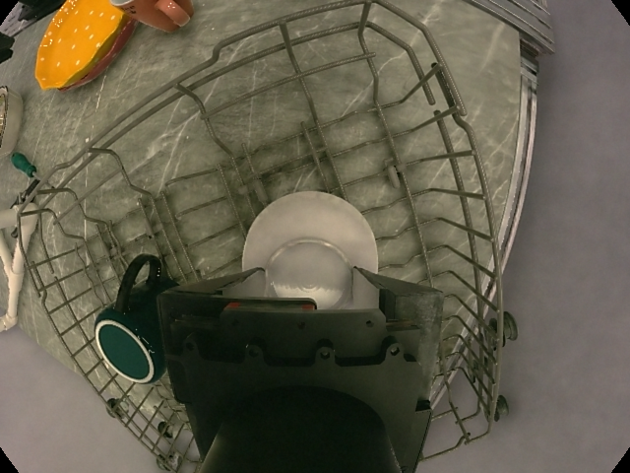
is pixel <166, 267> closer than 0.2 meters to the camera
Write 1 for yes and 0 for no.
0

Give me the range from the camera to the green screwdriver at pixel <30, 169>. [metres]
From the lens, the green screwdriver at pixel <30, 169> is about 0.219 meters away.

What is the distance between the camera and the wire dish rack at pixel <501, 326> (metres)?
Judging by eye, the wire dish rack at pixel <501, 326> is 0.157 meters from the camera.

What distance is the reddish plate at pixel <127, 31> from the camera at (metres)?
Measured from the camera, the reddish plate at pixel <127, 31> is 0.181 meters away.

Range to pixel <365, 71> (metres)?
Looking through the camera, pixel <365, 71> is about 0.212 meters away.

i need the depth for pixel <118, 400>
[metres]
Measured from the camera, pixel <118, 400> is 0.233 meters away.

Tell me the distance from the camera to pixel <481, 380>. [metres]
In camera coordinates, pixel <481, 380> has a depth of 0.209 meters.

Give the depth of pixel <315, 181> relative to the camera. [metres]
Pixel <315, 181> has a depth from the camera of 0.237 meters.

